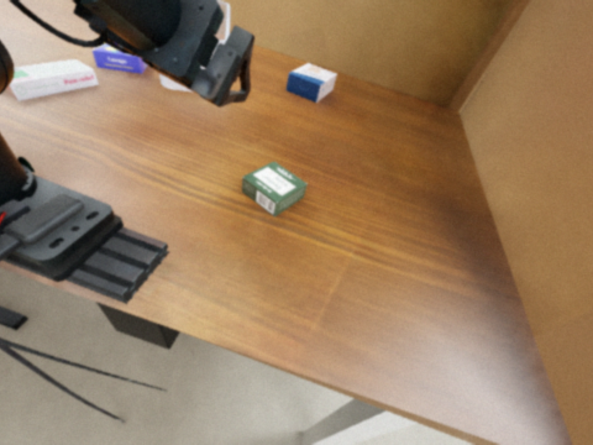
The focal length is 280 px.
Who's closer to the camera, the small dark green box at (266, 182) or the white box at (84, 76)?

Depth-wise, of the small dark green box at (266, 182) and the white box at (84, 76), the nearer is the small dark green box.

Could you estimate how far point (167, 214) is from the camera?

Seen from the camera, point (167, 214) lies at a depth of 12.7 inches.

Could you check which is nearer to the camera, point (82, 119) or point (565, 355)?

For point (82, 119) versus point (565, 355), closer to the camera is point (565, 355).

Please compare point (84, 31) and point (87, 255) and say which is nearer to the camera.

Looking at point (84, 31) and point (87, 255), the camera sits closer to point (87, 255).

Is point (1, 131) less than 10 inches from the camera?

nope

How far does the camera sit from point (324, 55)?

Seen from the camera, point (324, 55) lies at a depth of 30.6 inches.

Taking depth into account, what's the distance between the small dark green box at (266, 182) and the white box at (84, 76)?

A string stretched from the small dark green box at (266, 182) to the white box at (84, 76) would measure 15.2 inches.

